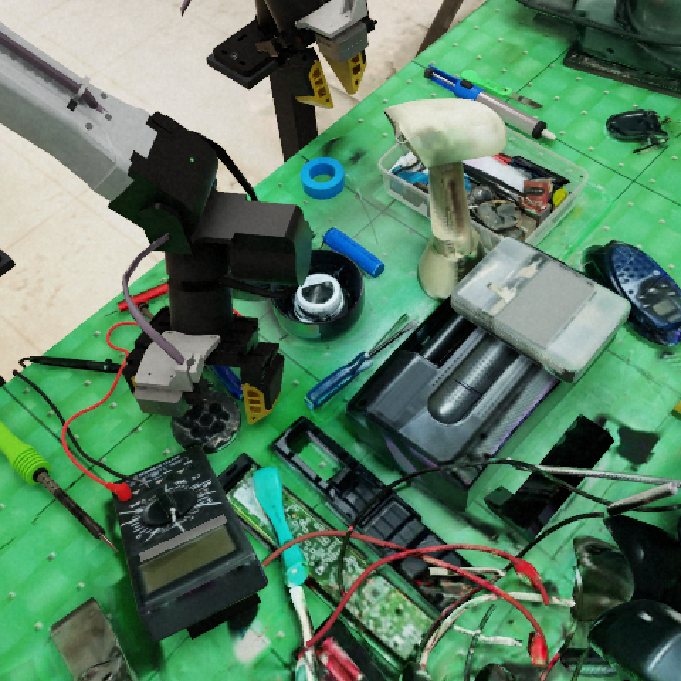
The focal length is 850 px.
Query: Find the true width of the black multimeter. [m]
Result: 0.090
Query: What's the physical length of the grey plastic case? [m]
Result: 0.140
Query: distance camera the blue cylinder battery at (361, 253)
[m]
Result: 0.922
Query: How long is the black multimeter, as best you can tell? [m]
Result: 0.156
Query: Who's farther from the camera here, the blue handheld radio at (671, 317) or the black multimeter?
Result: blue handheld radio
